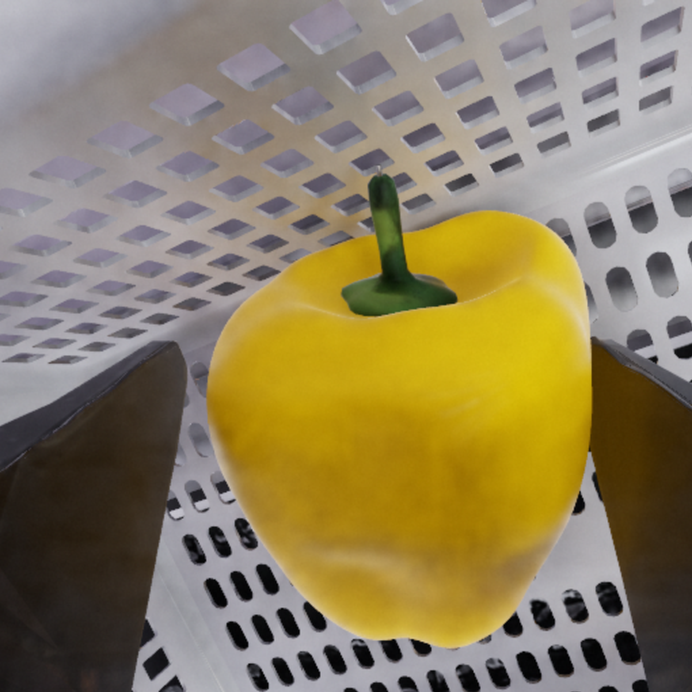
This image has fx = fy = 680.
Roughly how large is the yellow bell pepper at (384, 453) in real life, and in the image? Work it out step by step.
Actual size ≈ 9.0 cm
Edge pixels: (326, 617), (472, 211)
Apparent size = √((472 − 326)² + (617 − 211)²) = 431 px
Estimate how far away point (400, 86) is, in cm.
10.2
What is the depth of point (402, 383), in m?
0.101
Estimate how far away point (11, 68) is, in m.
0.074
